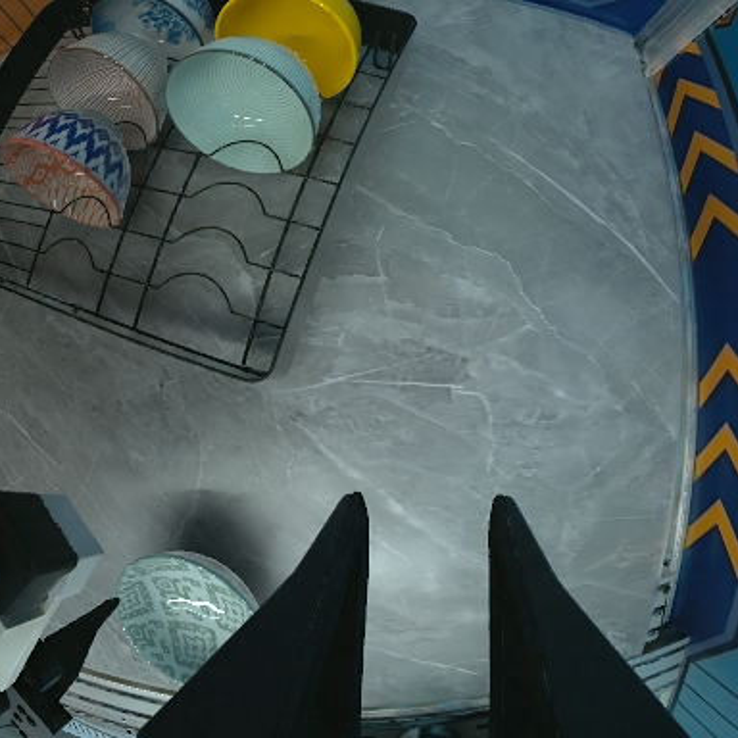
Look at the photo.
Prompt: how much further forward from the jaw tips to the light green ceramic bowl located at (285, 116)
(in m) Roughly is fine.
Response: 0.24 meters

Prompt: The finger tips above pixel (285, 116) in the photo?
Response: no

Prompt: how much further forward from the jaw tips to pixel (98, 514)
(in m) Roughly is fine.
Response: 0.07 meters

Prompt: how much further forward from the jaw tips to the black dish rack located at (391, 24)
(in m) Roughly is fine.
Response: 0.28 meters

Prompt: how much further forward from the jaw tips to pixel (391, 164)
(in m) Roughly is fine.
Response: 0.27 meters

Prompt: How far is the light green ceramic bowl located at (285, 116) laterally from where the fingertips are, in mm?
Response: 115 millimeters to the left

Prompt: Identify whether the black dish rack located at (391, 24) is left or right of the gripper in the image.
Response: left

